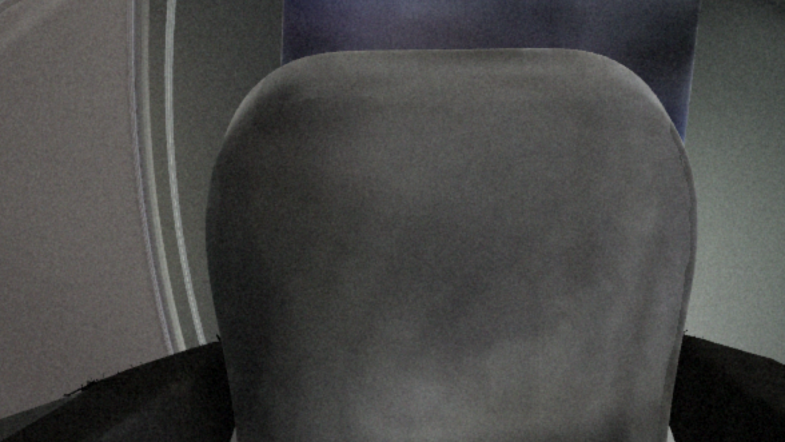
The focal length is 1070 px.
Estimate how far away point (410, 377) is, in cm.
12.1
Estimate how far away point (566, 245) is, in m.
0.120
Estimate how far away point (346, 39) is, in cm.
18.5
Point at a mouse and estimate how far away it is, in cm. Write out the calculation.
Location: (417, 398)
Edges: (214, 311), (687, 311)
Span in the image = 687 - 214 = 473 px
Physical span ≈ 5.7 cm
Distance = focal length × physical span / span in the image = 1070 × 5.7 / 473 = 12.9 cm
